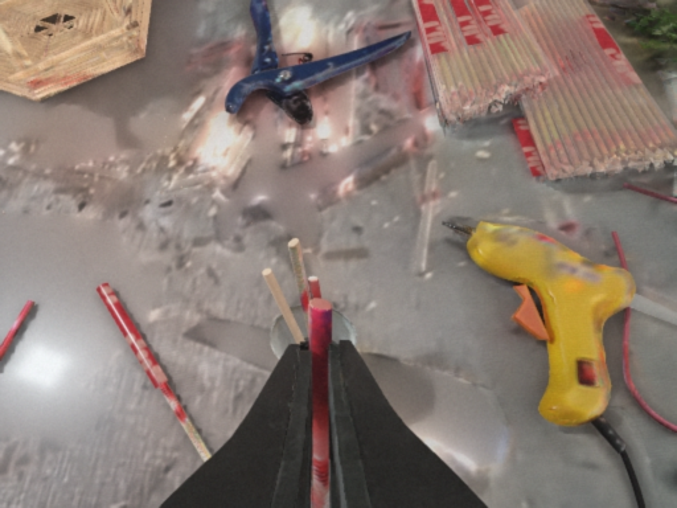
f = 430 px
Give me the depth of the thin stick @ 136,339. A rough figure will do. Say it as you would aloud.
Twenty-seven centimetres
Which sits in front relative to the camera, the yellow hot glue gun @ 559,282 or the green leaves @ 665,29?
The yellow hot glue gun
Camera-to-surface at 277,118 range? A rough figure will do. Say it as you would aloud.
Thirty-eight centimetres
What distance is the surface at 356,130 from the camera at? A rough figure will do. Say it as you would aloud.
Thirty-seven centimetres
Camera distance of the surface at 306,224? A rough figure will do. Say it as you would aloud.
Thirty-three centimetres
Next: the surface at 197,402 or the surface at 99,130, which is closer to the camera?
The surface at 197,402
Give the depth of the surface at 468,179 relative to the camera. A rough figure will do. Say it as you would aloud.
Thirty-five centimetres
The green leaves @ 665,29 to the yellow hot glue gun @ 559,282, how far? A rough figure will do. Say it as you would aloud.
Thirty-three centimetres
